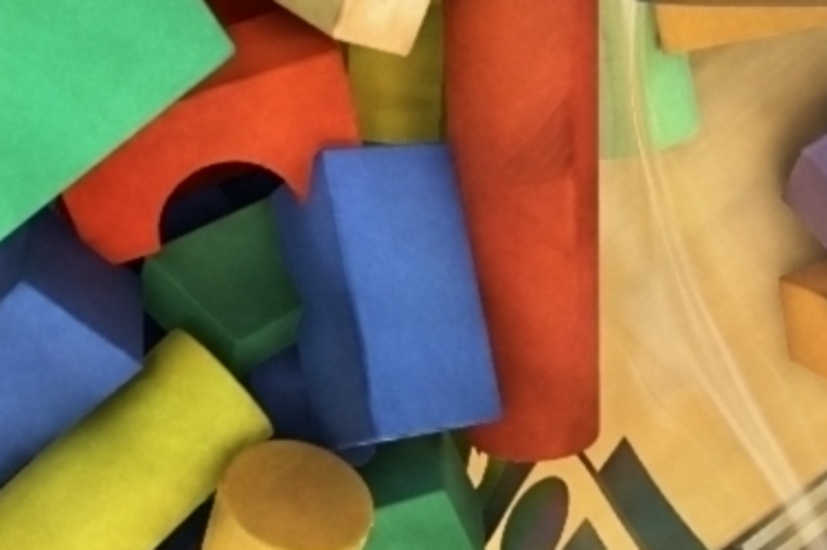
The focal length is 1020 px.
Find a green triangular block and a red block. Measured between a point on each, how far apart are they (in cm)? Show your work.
Green triangular block: pixel (77, 73), depth ≈ 20.6 cm
Red block: pixel (527, 185), depth ≈ 24.8 cm
Difference in the image plane ≈ 10.2 cm
Depth difference = 24.8 − 20.6 = 4.2 cm
Total distance = √(difference in the image plane² + depth difference²) = √(10.2² + 4.2²) = 11.0 cm
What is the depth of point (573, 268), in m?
0.258
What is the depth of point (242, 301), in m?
0.267
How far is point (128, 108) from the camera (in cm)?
21.4
